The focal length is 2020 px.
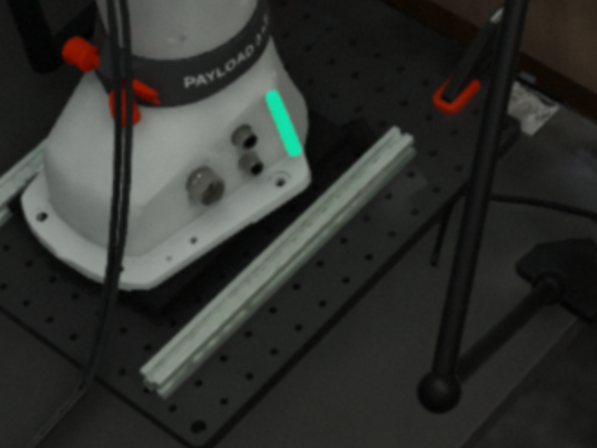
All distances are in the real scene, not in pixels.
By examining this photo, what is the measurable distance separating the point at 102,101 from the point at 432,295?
0.27 metres

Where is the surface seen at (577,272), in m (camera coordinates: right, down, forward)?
(0.199, 0.035, 1.434)

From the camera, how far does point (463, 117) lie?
1.54 metres

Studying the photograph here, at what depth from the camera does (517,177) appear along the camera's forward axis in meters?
1.51

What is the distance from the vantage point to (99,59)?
1.42 meters

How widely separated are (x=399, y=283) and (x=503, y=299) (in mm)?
78

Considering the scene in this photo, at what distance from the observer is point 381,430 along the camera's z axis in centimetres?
139.5

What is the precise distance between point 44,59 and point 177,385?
31.5cm

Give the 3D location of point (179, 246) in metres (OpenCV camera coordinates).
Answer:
(-0.084, 0.016, 1.457)

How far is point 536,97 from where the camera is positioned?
5.105 ft

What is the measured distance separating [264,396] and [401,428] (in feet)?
0.34

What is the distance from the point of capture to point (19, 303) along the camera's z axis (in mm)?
1498

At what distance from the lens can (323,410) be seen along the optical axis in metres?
1.41

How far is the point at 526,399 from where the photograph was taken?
226.2 cm

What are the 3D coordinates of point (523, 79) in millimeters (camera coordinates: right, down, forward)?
(176, -113, 1570)

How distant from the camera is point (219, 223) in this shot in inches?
57.69
